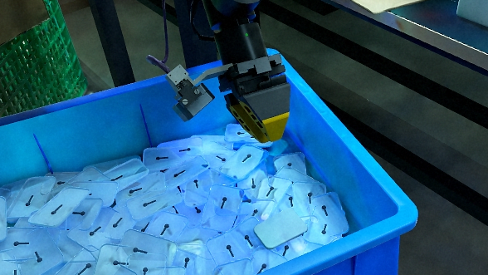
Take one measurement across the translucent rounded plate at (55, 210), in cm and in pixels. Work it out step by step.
Physical span: about 7.8 cm
Endpoints: (39, 225), (83, 187)
Span in the image = sqrt((83 - 39)^2 + (225 - 187)^2) = 58 px
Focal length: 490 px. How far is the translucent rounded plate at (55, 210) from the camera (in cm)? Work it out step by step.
Distance = focal length * physical span / span in the image = 490 * 7.8 / 58 = 65.9 cm
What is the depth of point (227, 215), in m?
0.701
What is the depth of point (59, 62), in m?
1.637
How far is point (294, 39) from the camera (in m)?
2.060
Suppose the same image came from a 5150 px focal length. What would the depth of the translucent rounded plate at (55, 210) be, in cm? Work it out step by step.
Distance = focal length * physical span / span in the image = 5150 * 7.8 / 58 = 692.6 cm
